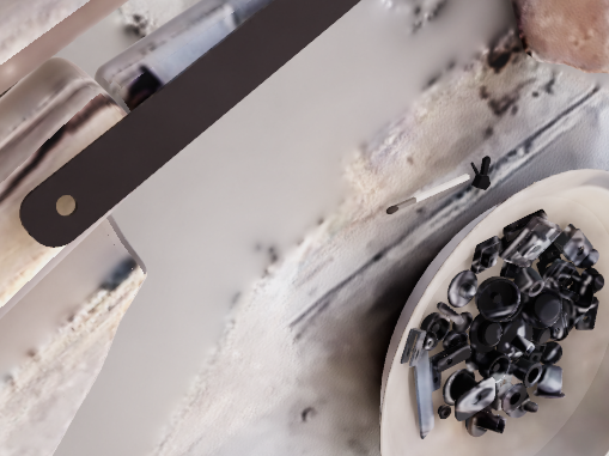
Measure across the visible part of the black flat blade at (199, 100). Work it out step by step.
Actual span ≈ 1.4 cm
Edge pixels: (177, 74), (216, 121)
Apparent span = sqrt((216 - 177)^2 + (121 - 74)^2) = 61 px
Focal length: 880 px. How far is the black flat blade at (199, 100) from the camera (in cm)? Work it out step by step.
Distance = focal length * actual span / apparent span = 880 * 1.4 / 61 = 20.2 cm
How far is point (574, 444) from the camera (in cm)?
51.7
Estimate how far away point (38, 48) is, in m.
0.18
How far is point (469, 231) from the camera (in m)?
0.38
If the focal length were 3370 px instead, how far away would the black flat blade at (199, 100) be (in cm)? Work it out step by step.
Distance = focal length * actual span / apparent span = 3370 * 1.4 / 61 = 77.3 cm
